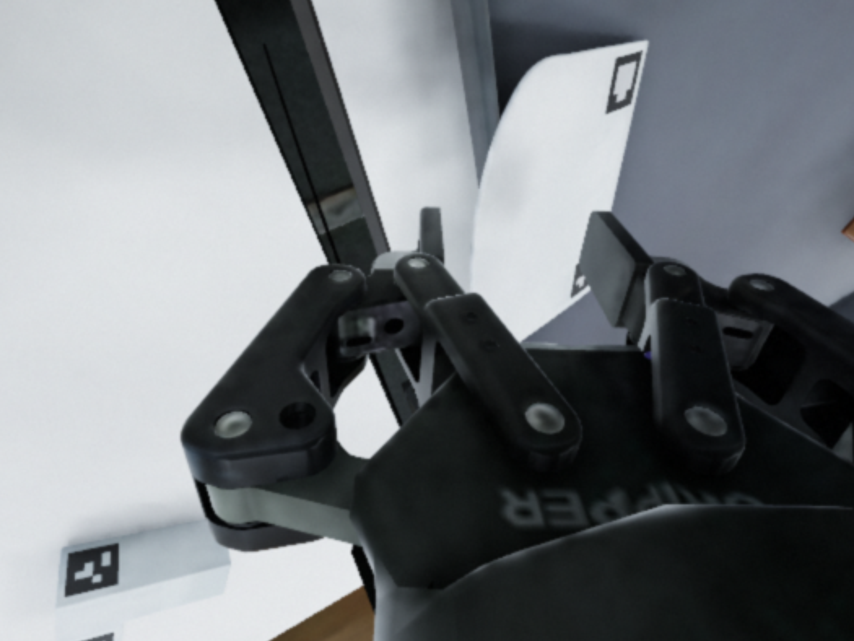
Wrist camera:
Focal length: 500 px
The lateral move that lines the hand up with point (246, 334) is 10 cm left.
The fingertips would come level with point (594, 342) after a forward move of 8 cm.
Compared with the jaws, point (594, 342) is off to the right.
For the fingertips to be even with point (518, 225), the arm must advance 1 cm.
